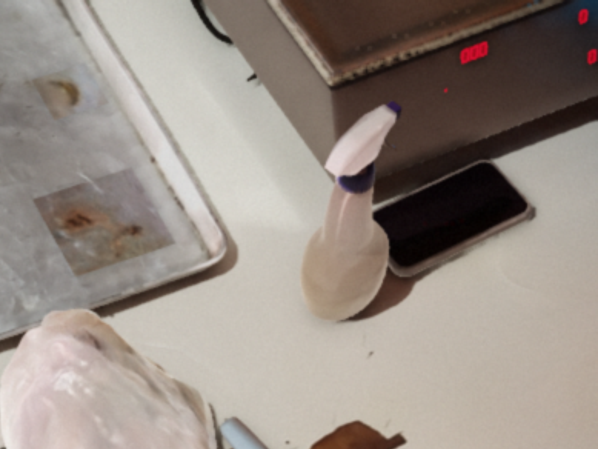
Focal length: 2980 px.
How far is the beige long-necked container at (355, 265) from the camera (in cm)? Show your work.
Actual size ≈ 7.3 cm
Opposite edges: (306, 244), (387, 261)
Size in the image = √((387 - 306)² + (261 - 244)²) = 83 px
Distance = focal length · actual size / size in the image = 2980 · 7.3 / 83 = 262.1 cm
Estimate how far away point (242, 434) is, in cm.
256.5
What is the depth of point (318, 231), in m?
2.639
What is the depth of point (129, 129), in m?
2.798
